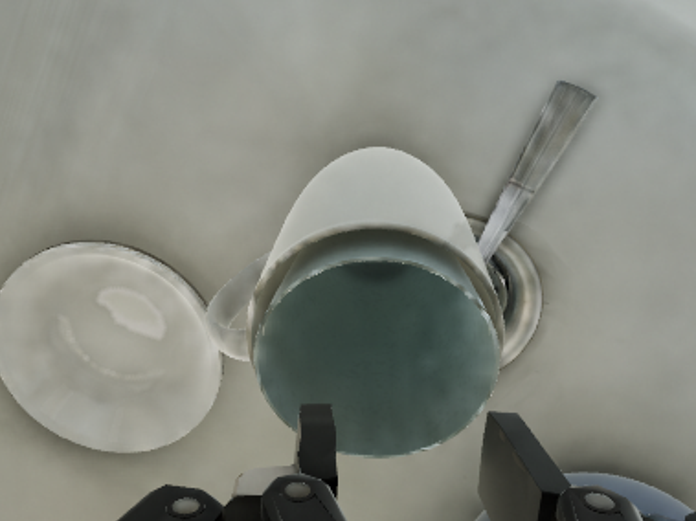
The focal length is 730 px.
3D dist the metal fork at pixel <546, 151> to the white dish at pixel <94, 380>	29.9 cm
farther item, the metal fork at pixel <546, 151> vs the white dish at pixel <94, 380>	The white dish
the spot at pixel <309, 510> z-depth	11.3 cm
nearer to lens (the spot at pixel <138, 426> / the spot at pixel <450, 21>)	The spot at pixel <450, 21>
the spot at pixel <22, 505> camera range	39.2 cm
